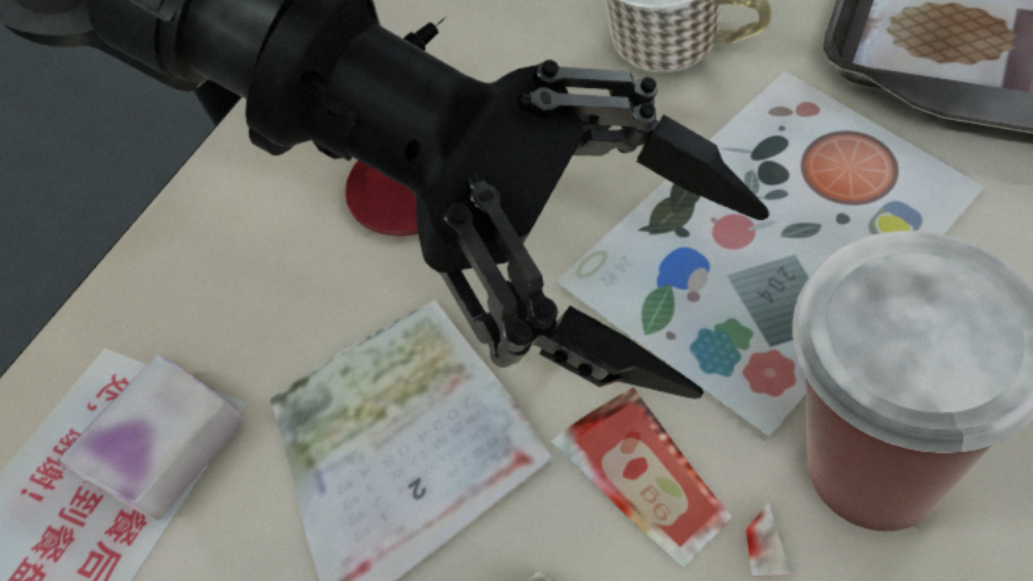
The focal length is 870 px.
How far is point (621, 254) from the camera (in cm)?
49.8
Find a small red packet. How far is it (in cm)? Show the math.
Pixel: (646, 449)
Endpoints: (589, 412), (714, 534)
Size in pixels = sqrt((714 - 589)**2 + (534 - 412)**2) = 175 px
Physical size ~ 8.6 cm
Depth = focal length * physical size / size in pixels = 870 * 8.6 / 175 = 42.8 cm
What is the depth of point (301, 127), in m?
0.318
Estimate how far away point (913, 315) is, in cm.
31.5
